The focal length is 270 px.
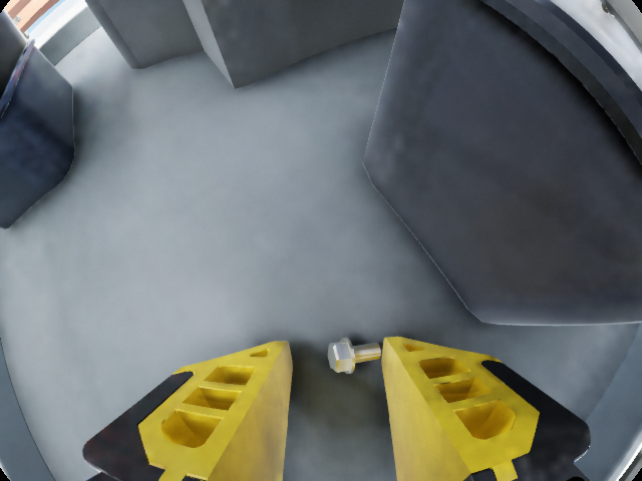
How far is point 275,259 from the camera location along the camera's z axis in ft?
0.332

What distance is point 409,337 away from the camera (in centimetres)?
9.2

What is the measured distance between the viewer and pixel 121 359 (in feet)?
0.302

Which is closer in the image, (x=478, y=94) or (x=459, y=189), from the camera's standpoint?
(x=478, y=94)

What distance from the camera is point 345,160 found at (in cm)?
11.1

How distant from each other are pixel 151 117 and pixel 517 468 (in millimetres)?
194

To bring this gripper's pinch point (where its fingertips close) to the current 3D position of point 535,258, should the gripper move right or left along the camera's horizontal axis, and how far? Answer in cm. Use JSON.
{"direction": "right", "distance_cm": 4.2}

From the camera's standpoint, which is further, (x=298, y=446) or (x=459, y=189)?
(x=298, y=446)

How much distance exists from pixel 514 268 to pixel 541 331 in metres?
0.067

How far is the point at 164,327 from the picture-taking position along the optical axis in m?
0.096

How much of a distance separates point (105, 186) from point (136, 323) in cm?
7.9

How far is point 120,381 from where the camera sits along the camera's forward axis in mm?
89

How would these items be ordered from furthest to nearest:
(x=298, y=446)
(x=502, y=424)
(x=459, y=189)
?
(x=298, y=446) > (x=459, y=189) > (x=502, y=424)

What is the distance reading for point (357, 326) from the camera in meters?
0.094

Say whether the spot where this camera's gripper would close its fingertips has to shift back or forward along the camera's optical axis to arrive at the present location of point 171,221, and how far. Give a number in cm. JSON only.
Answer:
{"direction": "forward", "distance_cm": 1.9}

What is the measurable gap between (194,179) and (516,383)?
0.135 metres

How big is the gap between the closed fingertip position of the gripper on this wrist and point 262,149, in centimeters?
8.9

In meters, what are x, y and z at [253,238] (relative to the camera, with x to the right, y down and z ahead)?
(-0.026, -0.001, 0.104)

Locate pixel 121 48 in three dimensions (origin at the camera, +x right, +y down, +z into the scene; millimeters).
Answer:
(-139, -134, 119)

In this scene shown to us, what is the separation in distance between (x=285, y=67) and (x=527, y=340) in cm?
18.0

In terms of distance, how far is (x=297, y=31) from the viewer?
0.108 meters

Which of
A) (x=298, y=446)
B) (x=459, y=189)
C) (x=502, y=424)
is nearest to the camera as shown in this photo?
(x=502, y=424)

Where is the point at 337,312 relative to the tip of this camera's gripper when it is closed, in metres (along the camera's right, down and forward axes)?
(0.000, -0.013, 0.007)

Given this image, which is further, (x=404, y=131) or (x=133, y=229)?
(x=133, y=229)

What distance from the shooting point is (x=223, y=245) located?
0.340ft

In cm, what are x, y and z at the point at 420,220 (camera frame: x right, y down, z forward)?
(3.4, -0.7, 8.7)

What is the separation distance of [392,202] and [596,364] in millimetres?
145
